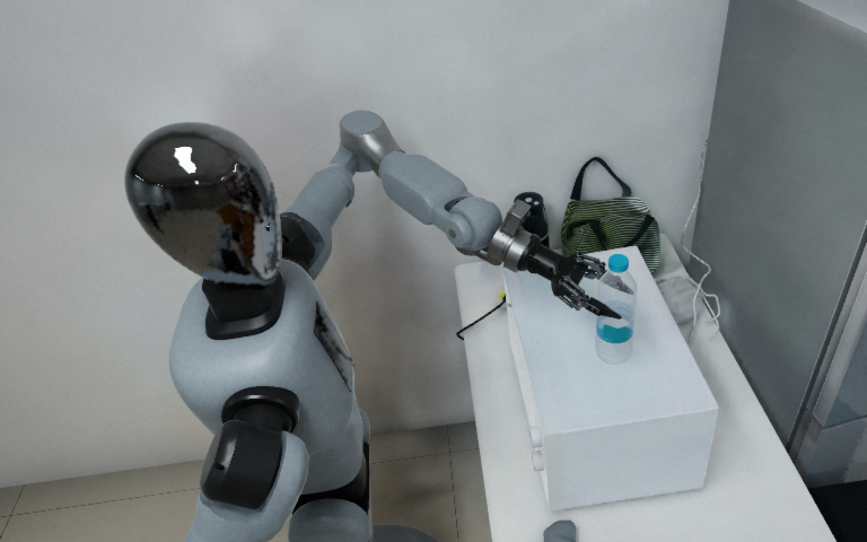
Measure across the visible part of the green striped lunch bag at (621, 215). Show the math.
Real size ~ 23.3 cm
Edge pixels: (567, 204), (657, 223)
Apparent size = sqrt((657 - 567)**2 + (223 - 204)**2) = 92 px
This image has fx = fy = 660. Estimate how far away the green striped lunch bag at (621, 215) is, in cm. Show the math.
Depth = focal length * real size / apparent size = 660 * 23.3 / 92 = 167.2 cm
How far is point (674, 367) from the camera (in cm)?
120.6
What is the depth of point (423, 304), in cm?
202.2
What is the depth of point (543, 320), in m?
1.343
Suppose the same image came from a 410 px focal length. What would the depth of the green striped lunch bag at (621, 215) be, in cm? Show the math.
Depth = focal length * real size / apparent size = 410 * 23.3 / 92 = 103.8 cm
